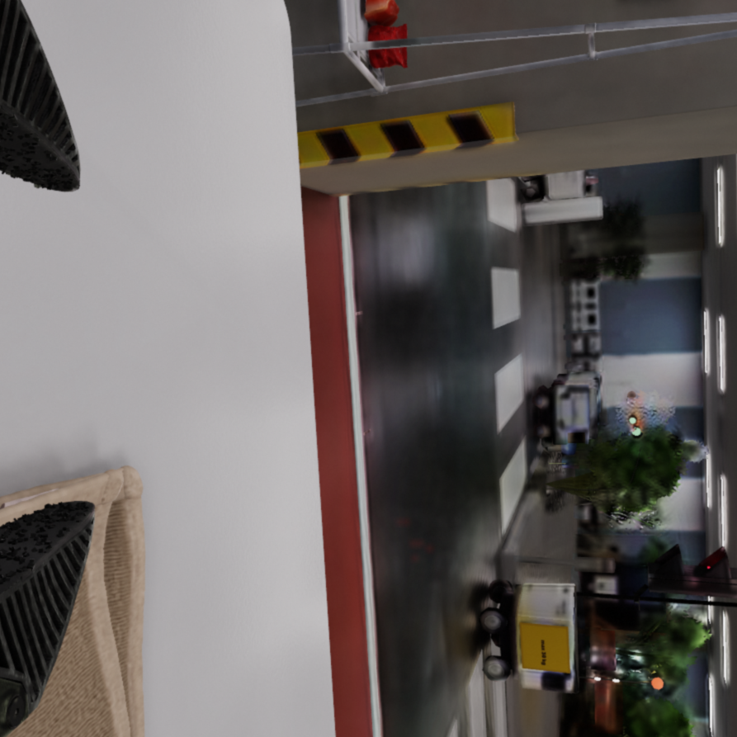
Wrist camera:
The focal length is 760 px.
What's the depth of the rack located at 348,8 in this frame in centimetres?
Approximately 175.4 centimeters.
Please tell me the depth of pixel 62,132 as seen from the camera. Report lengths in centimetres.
It's roughly 16.6 centimeters from the lens.
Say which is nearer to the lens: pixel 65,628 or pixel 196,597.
Pixel 65,628 sits closer.
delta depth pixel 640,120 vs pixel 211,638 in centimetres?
I'd say 142.7 centimeters.
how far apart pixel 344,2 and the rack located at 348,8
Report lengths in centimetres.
About 4.9 centimeters apart.
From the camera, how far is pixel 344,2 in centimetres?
I'd say 170.7 centimeters.
